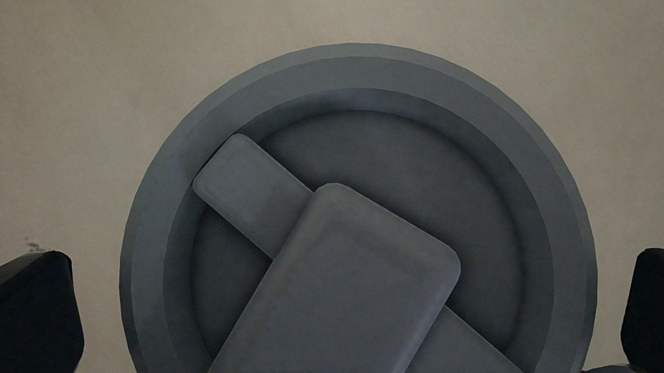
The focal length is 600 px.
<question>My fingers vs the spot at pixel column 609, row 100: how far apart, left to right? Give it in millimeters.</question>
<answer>right 103</answer>
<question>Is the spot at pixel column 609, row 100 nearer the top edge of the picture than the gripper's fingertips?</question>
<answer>yes</answer>
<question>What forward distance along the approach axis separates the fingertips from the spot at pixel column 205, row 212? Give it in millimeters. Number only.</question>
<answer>7</answer>
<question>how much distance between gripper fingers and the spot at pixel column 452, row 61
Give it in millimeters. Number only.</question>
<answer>157</answer>
